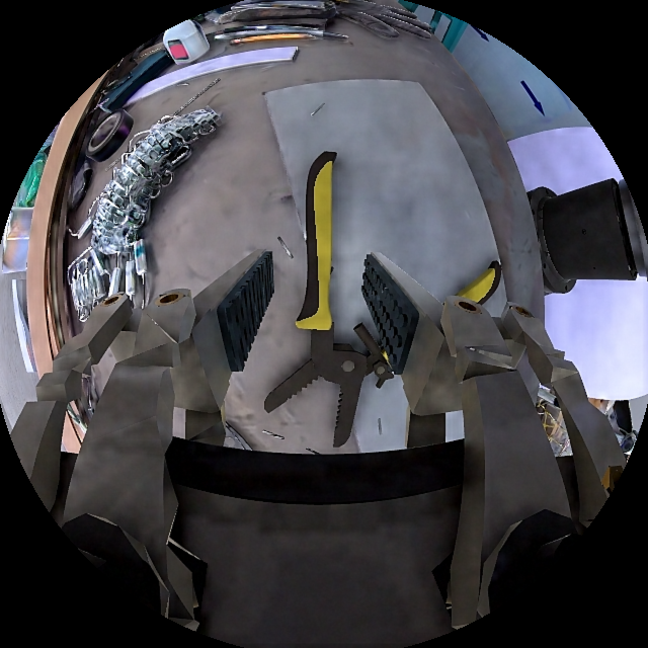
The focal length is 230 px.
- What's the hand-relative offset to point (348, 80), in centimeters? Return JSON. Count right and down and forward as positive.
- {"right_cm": 2.5, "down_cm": -14.5, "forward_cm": 10.2}
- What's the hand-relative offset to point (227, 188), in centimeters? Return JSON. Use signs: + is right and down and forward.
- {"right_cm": -6.1, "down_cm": -4.4, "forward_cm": 5.9}
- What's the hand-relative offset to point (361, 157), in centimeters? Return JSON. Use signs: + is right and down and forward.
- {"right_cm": 2.9, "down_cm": -6.2, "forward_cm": 6.4}
